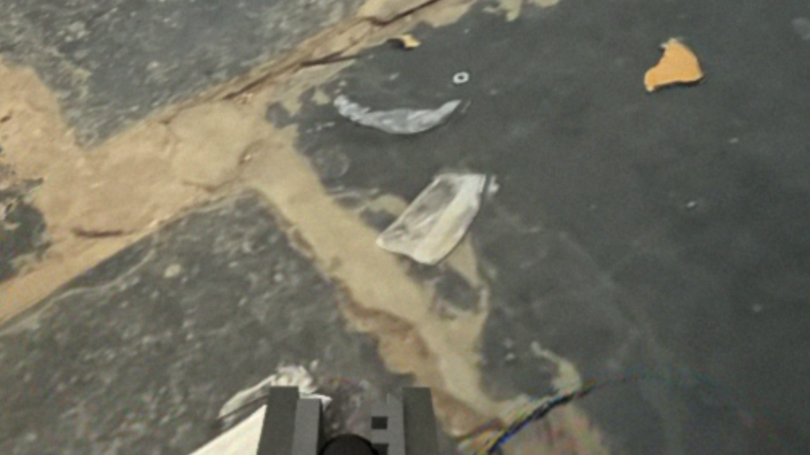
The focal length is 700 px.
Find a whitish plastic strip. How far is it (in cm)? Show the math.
Position in the image: (409, 116)
Opposite edges: (338, 112), (446, 118)
Span in the image = sqrt((446 - 338)^2 + (118 - 112)^2) = 108 px
True span: about 6.4 cm
Distance = focal length * true span / span in the image = 700 * 6.4 / 108 = 41.5 cm
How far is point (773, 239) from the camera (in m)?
0.339
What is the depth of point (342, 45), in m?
0.459
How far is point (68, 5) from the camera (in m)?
0.525
